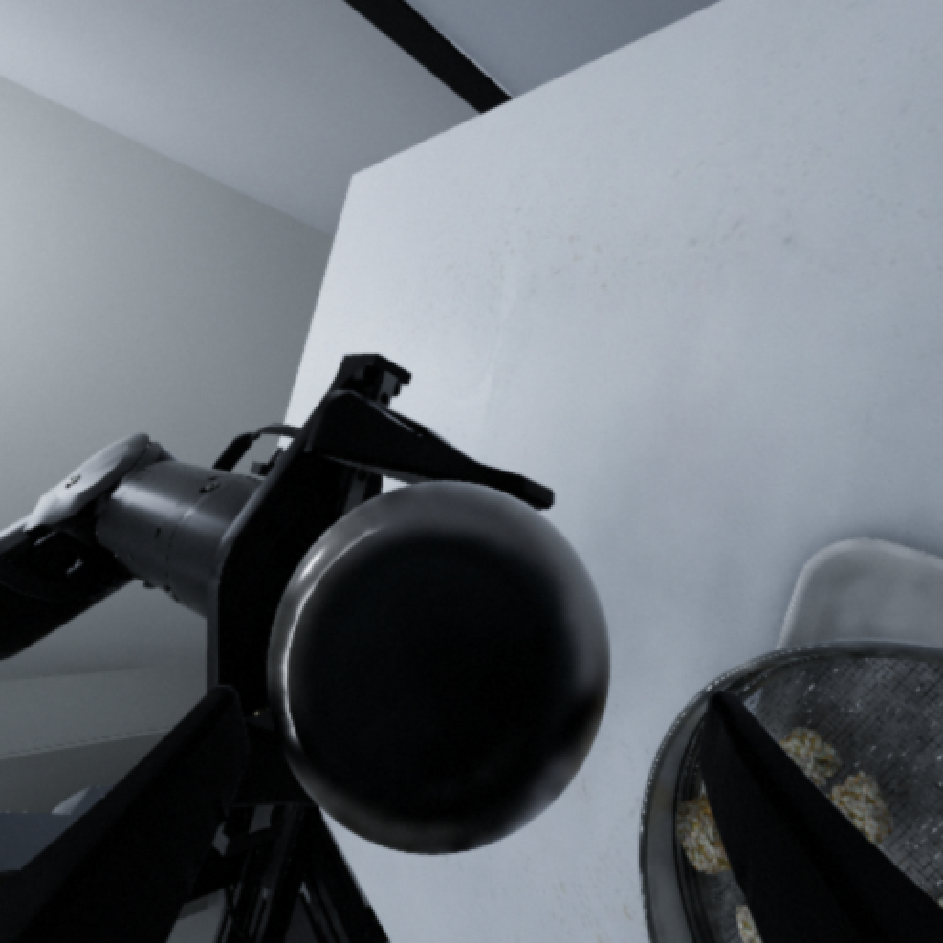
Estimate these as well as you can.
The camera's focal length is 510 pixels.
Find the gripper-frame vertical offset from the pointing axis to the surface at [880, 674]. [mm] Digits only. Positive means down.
78
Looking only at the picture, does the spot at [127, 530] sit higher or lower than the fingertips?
higher
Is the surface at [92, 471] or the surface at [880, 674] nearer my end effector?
surface at [880, 674]
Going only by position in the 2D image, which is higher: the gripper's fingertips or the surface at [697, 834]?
the gripper's fingertips
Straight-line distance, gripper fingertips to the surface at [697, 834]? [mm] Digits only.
182
